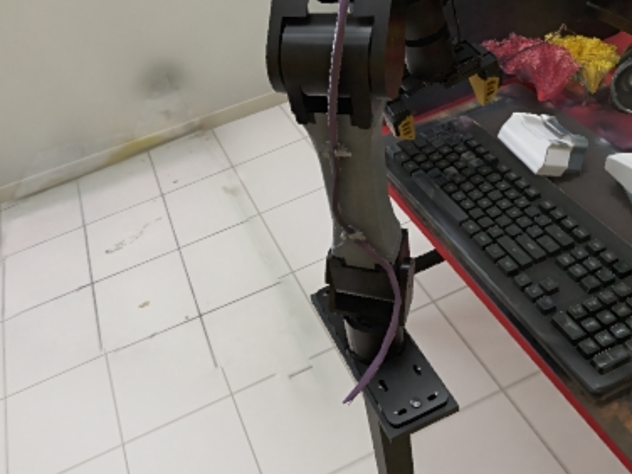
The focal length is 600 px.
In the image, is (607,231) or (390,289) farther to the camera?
(607,231)

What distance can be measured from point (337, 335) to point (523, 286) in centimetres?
22.0

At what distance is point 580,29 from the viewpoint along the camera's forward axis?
3.425 feet

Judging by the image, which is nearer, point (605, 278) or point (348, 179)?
point (348, 179)

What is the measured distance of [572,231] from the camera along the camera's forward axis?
0.757 meters

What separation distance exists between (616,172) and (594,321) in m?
0.231

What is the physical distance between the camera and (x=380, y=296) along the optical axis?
0.630m

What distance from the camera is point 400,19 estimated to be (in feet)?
1.436

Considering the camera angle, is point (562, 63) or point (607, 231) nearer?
point (607, 231)

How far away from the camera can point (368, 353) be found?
26.72 inches

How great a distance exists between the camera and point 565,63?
0.938 metres

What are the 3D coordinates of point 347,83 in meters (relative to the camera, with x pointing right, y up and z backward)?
(0.023, 0.112, -0.431)

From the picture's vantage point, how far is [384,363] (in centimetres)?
68.9

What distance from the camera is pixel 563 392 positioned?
665 millimetres

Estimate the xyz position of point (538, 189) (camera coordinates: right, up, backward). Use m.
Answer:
(0.296, 0.066, -0.824)

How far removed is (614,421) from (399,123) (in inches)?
15.34

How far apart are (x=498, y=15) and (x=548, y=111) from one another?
17.4 centimetres
